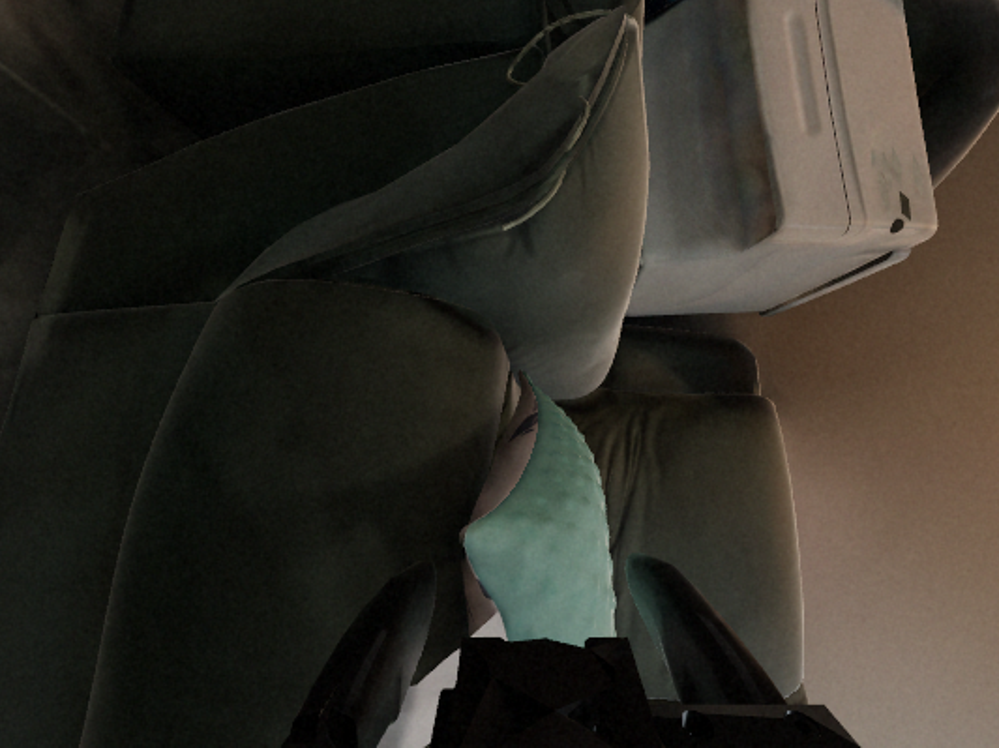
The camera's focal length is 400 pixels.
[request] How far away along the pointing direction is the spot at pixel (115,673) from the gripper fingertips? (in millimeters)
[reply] Around 31 millimeters to go.
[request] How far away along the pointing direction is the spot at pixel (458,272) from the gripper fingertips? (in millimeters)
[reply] Around 99 millimeters to go.
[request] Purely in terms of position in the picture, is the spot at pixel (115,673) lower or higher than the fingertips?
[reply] The spot at pixel (115,673) is lower in the picture.
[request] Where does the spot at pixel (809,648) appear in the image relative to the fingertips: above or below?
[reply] The spot at pixel (809,648) appears below the fingertips in the image.
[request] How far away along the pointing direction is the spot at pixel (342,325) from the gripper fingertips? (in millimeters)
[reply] Around 73 millimeters to go.
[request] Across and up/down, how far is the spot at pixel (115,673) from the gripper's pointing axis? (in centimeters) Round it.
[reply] It's 20 centimeters left and 7 centimeters down.
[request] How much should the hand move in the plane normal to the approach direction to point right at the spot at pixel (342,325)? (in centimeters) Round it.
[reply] Go 10 centimeters left and 10 centimeters up.
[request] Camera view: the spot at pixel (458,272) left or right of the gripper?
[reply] Left.
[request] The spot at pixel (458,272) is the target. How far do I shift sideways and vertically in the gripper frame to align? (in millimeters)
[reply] It's 41 millimeters left and 134 millimeters up.
